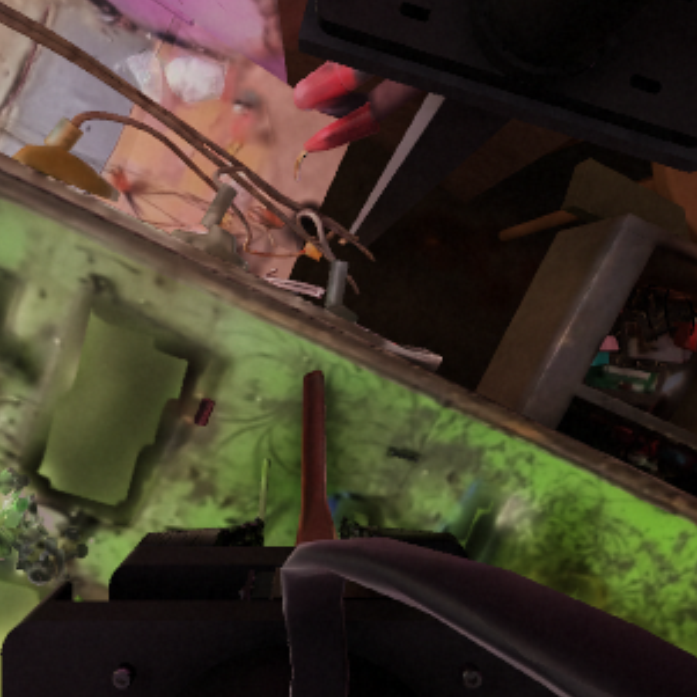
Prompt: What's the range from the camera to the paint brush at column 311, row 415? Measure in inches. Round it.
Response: Looks like 9in.

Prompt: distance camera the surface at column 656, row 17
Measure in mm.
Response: I'd estimate 212mm.

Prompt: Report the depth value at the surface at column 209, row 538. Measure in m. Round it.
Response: Roughly 0.10m.

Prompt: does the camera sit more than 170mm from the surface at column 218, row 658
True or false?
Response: false

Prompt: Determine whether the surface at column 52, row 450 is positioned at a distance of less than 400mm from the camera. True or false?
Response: true

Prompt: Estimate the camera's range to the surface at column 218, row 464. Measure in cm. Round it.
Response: That's 23cm.

